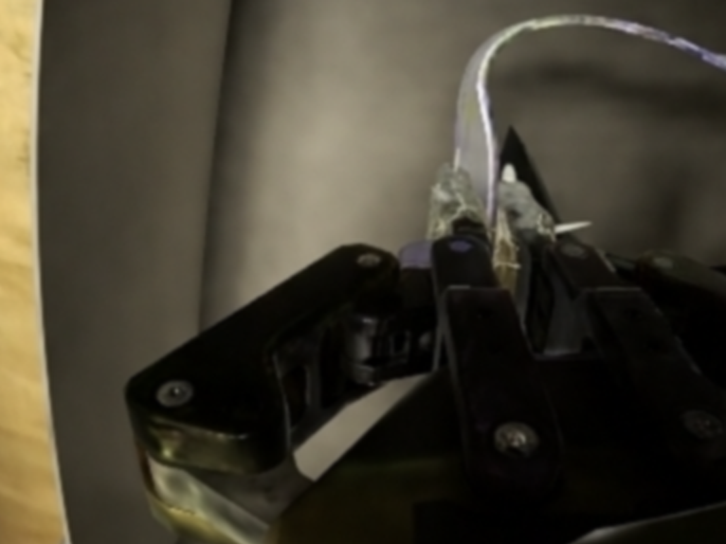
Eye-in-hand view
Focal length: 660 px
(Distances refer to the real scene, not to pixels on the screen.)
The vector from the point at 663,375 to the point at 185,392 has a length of 0.07 m.
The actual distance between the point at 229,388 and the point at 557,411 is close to 0.05 m.
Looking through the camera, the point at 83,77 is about 0.15 m away.
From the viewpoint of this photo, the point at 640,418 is 0.08 m away.
